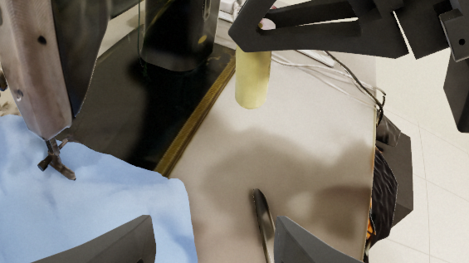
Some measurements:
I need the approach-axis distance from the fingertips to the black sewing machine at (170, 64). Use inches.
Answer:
12.9 in
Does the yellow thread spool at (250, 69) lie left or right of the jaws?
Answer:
right
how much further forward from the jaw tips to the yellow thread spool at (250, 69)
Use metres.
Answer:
0.087 m
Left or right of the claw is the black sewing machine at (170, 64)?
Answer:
left
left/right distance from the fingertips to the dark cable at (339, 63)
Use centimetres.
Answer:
right: 15.9 cm
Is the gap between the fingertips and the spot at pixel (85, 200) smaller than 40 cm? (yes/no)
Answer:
yes
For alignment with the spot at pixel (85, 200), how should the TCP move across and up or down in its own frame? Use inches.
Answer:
left: 4.9 in; down: 3.0 in
